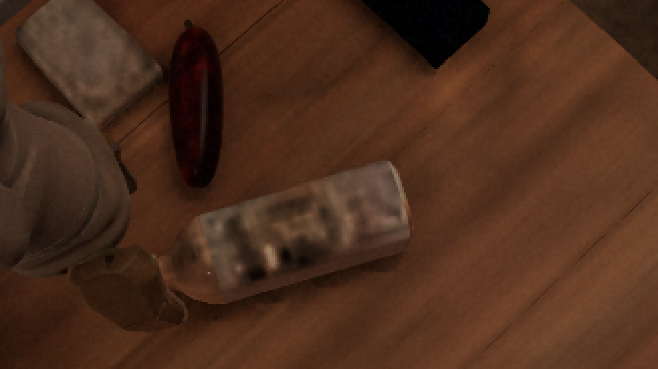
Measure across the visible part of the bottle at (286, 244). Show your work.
Physical span ≈ 6.9 cm
Edges: (271, 193), (297, 281)
Apparent span = √((297 - 271)² + (281 - 193)²) = 92 px
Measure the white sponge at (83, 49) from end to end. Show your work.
Physical span ≈ 10.8 cm
Edges: (44, 6), (133, 104)
Apparent span = √((133 - 44)² + (104 - 6)²) = 132 px
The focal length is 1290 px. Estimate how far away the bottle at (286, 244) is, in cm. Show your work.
Depth = focal length × physical span / apparent span = 1290 × 6.9 / 92 = 96.8 cm
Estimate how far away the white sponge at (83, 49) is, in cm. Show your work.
Depth = focal length × physical span / apparent span = 1290 × 10.8 / 132 = 105.5 cm
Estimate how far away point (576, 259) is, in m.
0.98
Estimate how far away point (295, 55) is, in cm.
103.2
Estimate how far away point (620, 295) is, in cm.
97.7
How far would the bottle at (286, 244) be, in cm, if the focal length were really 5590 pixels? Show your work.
Depth = focal length × physical span / apparent span = 5590 × 6.9 / 92 = 419.2 cm
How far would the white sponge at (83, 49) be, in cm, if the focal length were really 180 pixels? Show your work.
Depth = focal length × physical span / apparent span = 180 × 10.8 / 132 = 14.7 cm
